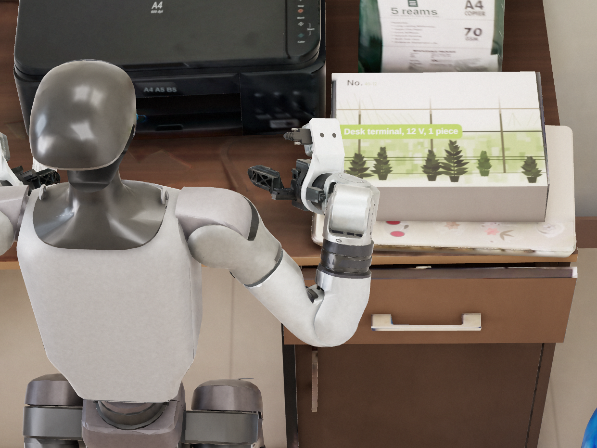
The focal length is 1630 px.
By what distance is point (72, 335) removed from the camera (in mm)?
1981

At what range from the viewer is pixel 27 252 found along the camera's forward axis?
6.257ft

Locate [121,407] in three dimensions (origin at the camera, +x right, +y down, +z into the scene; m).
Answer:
(-0.228, 0.237, 2.102)

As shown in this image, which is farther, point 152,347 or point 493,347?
point 493,347

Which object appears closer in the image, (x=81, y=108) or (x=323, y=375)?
(x=81, y=108)

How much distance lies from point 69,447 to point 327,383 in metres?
0.517

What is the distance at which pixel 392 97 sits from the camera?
232.9 cm

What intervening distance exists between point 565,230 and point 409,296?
0.237 metres

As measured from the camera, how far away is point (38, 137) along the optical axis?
1.752 metres

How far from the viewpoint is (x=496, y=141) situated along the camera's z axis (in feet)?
7.451

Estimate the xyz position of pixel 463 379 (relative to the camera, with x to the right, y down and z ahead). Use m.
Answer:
(0.262, 0.247, 2.577)

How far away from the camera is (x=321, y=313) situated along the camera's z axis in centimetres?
197.7

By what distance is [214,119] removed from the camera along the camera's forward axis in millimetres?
2423

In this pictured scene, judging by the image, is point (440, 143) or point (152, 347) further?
point (440, 143)

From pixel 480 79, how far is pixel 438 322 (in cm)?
35.6

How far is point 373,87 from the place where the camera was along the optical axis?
2.342 meters

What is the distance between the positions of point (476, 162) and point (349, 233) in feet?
1.121

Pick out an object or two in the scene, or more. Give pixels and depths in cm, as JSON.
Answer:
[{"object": "floral laptop", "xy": [562, 186], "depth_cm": 231.7}]
